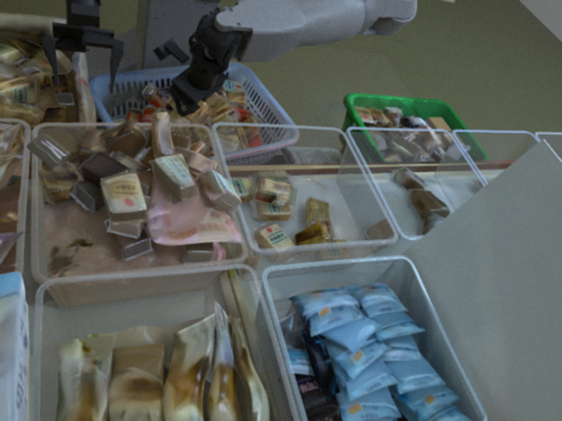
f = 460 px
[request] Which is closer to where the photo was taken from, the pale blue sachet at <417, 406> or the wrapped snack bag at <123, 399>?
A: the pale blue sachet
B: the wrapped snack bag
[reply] B
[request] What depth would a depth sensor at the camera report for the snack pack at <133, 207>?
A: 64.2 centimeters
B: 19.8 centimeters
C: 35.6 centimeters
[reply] A
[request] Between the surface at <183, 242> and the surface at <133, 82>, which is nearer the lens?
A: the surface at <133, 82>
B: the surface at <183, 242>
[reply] B
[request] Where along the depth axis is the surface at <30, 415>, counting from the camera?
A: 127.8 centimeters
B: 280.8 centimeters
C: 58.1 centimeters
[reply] C
